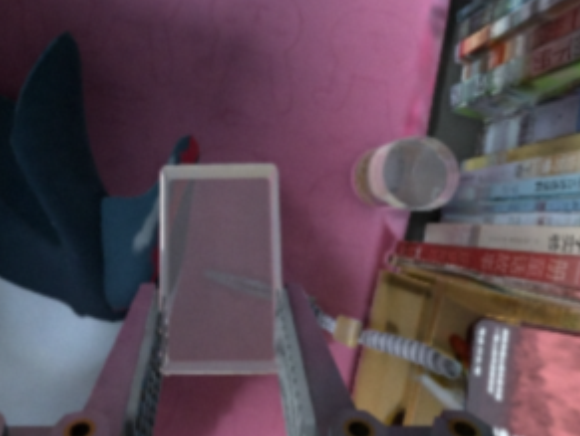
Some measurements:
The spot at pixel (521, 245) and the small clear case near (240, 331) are 9.5 inches apart.
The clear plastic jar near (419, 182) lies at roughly 14.5 inches from the camera.
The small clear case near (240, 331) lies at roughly 5.6 inches from the camera.
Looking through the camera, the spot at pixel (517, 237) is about 13.0 inches away.
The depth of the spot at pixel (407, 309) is 14.2 inches.
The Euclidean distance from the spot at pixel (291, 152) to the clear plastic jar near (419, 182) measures 3.9 inches.
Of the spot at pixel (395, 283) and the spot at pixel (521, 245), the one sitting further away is the spot at pixel (395, 283).
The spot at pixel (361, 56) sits 16.2 inches from the camera.
